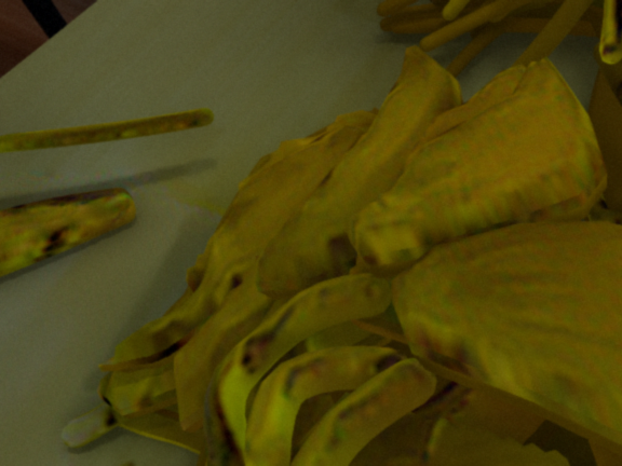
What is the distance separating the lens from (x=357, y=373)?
168mm

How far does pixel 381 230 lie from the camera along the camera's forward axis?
0.169 metres

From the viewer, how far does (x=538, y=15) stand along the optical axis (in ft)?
1.058

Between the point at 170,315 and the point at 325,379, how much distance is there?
0.256 ft

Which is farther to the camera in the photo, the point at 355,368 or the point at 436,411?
the point at 436,411

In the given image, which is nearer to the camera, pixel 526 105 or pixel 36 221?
pixel 526 105

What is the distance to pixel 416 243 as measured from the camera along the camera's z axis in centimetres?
16.9

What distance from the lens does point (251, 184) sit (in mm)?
235

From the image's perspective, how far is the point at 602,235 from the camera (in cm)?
16.7

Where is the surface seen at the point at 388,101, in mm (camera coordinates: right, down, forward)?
(21, -36, 215)

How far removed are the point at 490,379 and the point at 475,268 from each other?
2.5cm

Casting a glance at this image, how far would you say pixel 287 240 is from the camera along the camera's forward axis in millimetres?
192

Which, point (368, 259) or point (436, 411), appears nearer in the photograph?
point (368, 259)

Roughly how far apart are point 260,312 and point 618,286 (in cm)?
9.1

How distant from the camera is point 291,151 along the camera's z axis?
0.823 ft

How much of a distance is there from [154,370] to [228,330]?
4.3cm

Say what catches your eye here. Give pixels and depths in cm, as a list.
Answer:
- yellow petal (484,192): 17.3 cm

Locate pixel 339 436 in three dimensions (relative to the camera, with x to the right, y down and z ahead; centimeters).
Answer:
(0.6, 4.0, 15.3)
